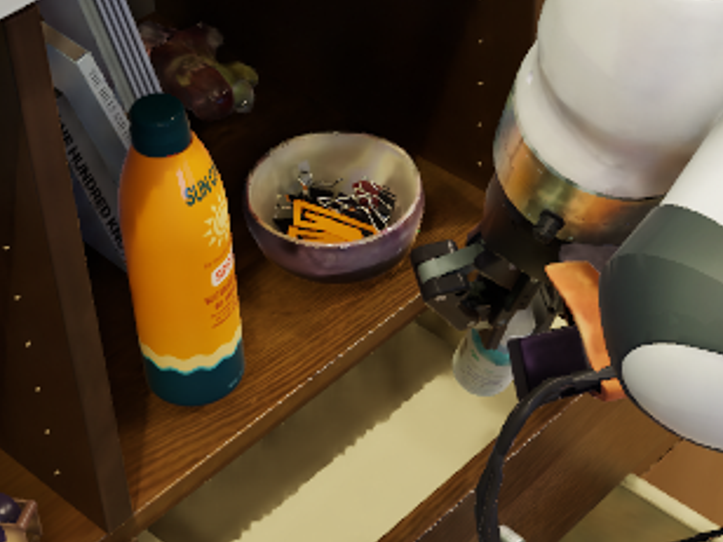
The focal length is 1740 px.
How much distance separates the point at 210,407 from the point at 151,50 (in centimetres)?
32.5

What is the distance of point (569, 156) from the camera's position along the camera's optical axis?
695mm

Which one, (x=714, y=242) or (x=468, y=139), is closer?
(x=714, y=242)

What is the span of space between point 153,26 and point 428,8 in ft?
0.842

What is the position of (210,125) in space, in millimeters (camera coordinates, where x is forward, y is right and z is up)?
(1196, -104, 100)

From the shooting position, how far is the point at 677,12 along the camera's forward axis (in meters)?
0.599

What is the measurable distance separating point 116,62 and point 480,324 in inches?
11.27

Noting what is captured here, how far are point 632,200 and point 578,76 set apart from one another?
0.253ft

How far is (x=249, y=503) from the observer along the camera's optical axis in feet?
3.626

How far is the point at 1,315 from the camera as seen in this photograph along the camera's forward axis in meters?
0.879

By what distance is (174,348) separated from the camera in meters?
0.965

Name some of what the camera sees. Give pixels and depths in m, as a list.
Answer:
- orange sunscreen bottle (167, 292): 0.936 m

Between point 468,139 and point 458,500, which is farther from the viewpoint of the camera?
point 468,139

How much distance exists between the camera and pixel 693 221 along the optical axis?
0.601 m

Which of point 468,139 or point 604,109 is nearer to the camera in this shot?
point 604,109

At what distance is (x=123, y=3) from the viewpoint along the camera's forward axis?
100.2cm

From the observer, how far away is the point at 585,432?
104.3cm

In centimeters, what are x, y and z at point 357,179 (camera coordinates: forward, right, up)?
(112.6, -0.2, 5.9)
